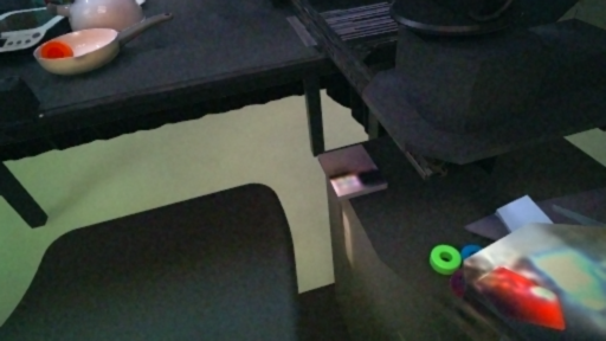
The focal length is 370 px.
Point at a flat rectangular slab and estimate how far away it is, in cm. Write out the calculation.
Location: (342, 177)
Edge pixels: (326, 178), (374, 165)
Size in the image = √((374 − 326)² + (178 − 165)²) = 50 px
True size ≈ 8.6 cm
Depth = focal length × true size ÷ size in the image = 370 × 8.6 ÷ 50 = 63.6 cm
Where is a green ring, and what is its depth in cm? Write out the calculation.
Location: (450, 256)
Edge pixels: (445, 245), (445, 274)
Size in the image = 274 − 245 = 29 px
True size ≈ 3.8 cm
Depth = focal length × true size ÷ size in the image = 370 × 3.8 ÷ 29 = 48.5 cm
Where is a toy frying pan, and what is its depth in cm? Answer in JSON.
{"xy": [100, 52], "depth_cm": 51.8}
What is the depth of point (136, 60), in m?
0.548
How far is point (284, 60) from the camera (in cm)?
49.5
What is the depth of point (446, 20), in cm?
27.4
